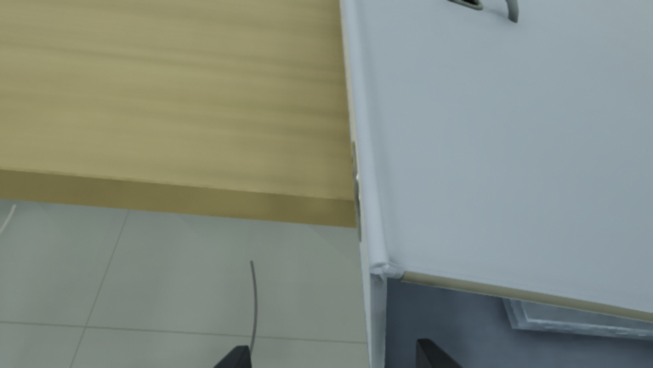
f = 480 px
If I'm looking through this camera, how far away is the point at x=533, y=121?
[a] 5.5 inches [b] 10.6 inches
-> a
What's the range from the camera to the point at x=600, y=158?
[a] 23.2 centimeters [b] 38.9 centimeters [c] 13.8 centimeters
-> c
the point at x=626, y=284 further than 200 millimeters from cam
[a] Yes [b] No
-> b
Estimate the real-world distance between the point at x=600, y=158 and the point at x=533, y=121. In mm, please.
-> 22 millimeters
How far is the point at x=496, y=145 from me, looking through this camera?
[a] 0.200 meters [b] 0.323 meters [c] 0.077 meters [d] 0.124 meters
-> d
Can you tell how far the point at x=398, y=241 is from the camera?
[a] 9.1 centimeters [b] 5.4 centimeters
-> a
